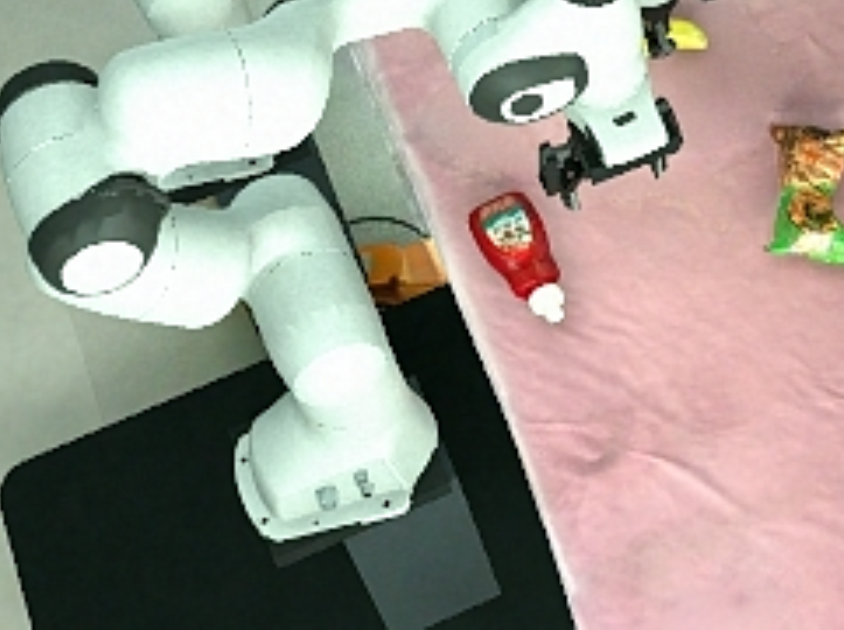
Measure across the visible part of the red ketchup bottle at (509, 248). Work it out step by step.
Physical size ≈ 7.8 cm
Edges: (487, 261), (546, 228)
Size in pixels = √((546 − 487)² + (261 − 228)²) = 68 px
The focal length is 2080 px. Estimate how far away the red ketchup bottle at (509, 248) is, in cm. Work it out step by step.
Depth = focal length × physical size / size in pixels = 2080 × 7.8 / 68 = 238.6 cm
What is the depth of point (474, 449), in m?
2.908
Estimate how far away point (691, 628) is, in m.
2.143
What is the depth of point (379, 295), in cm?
323.4
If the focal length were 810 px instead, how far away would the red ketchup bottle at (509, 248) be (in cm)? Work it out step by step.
Depth = focal length × physical size / size in pixels = 810 × 7.8 / 68 = 92.9 cm
